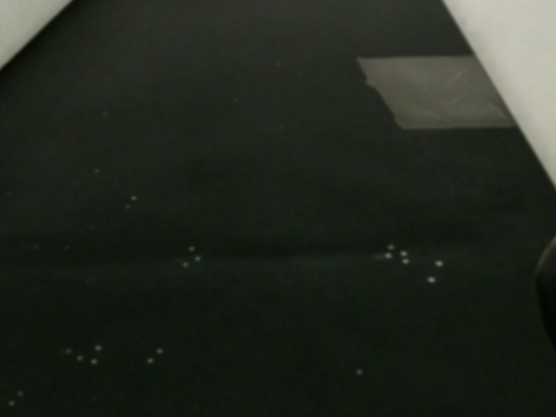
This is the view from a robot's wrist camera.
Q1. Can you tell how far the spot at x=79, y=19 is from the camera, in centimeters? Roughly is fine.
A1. Approximately 40 centimeters.

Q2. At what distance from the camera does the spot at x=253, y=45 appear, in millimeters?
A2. Approximately 383 millimeters.

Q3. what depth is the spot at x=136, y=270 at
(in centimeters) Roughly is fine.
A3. Approximately 26 centimeters.

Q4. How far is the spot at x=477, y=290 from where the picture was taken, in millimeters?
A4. Approximately 253 millimeters.

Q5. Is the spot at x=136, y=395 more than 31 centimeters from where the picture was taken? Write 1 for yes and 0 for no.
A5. 0

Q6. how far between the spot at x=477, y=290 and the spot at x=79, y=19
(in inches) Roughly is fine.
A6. Approximately 10 inches.

